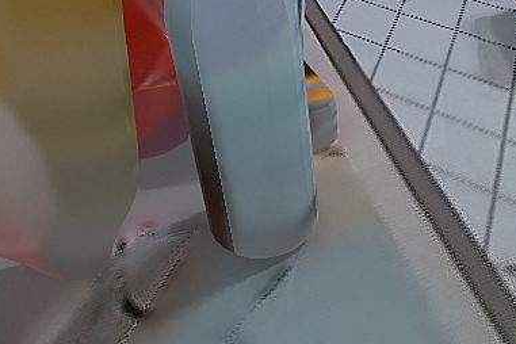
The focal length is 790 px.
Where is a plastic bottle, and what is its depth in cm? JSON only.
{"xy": [271, 174], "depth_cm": 46.5}
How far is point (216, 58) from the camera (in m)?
0.41
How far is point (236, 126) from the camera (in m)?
0.44
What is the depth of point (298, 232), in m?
0.50
